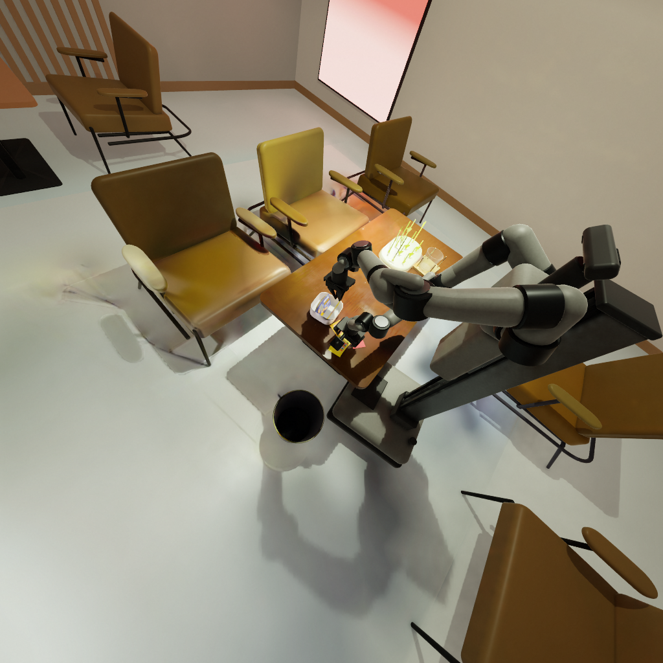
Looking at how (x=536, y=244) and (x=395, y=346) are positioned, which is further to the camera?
(x=395, y=346)

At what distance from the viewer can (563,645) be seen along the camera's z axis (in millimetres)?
882

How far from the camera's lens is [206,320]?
1.17 metres

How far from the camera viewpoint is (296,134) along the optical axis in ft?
5.09

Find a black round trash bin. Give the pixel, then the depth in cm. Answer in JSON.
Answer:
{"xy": [296, 420], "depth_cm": 141.6}

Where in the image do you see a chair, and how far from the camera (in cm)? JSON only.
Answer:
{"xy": [206, 284], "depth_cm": 126.8}

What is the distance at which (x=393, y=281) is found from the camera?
21.68 inches

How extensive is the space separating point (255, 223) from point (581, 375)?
2.28m

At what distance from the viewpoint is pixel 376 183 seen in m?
2.24

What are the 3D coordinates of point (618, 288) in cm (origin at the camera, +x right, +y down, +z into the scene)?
(64.0, -9.6, 54.9)

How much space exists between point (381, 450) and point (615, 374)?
1505 mm

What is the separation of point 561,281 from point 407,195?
2.01m

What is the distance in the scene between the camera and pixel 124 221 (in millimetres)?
1096

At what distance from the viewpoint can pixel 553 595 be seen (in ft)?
3.11

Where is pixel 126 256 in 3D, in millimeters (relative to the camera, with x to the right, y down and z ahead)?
(-894, -329, 1075)

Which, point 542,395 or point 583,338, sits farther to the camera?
point 542,395

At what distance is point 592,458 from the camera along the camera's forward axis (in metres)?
1.52

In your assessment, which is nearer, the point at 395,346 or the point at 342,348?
the point at 342,348

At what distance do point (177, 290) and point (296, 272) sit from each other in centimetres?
59.7
